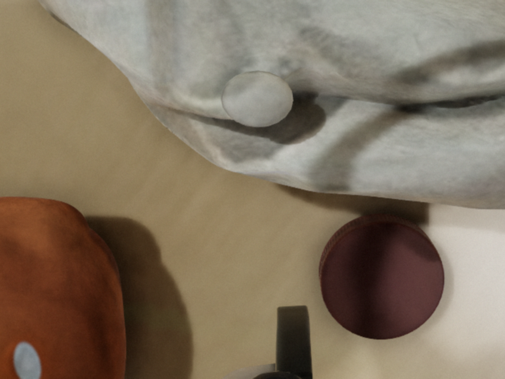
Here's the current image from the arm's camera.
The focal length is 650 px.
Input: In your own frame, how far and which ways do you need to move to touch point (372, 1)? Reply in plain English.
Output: The fingertips need to go 12 mm left, 84 mm up and 10 mm forward.
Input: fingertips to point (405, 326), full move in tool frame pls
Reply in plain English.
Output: The fingertips will meet point (405, 326) after a gripper-frame move of 6 mm right, 18 mm down and 42 mm forward.
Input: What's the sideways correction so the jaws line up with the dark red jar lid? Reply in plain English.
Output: 3 mm left to line up with the dark red jar lid.
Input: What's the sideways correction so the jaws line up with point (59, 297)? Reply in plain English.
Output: Probably 95 mm left.
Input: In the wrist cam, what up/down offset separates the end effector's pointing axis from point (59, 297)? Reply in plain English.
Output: Looks like 6 mm up.
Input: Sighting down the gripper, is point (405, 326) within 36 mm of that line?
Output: yep
